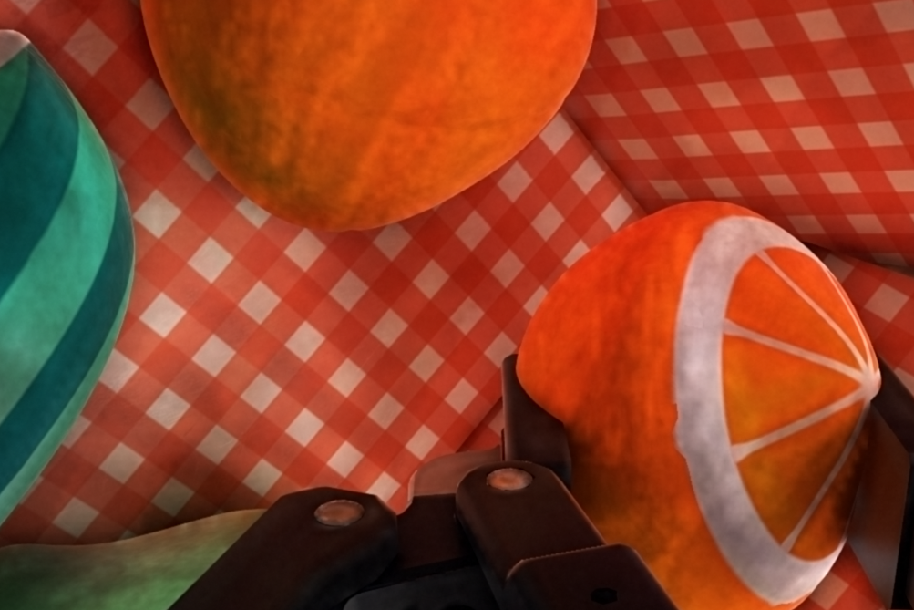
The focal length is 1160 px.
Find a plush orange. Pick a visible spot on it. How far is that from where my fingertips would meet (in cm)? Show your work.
Where the fingertips would meet: at (682, 406), depth: about 17.3 cm
Plush orange: at (743, 487), depth: about 13.9 cm
Ahead = object depth - fingertip depth = 13.9 - 17.3 = -3.4 cm
Right of the fingertips: about 0.2 cm
Down from the fingertips: about 1.1 cm
Total distance = sqrt(ahead^2 + right^2 + down^2) = sqrt((-3.4)^2 + 0.2^2 + 1.1^2) = 3.6 cm
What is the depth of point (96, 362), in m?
0.13
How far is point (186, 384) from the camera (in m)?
0.18
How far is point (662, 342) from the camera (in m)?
0.14
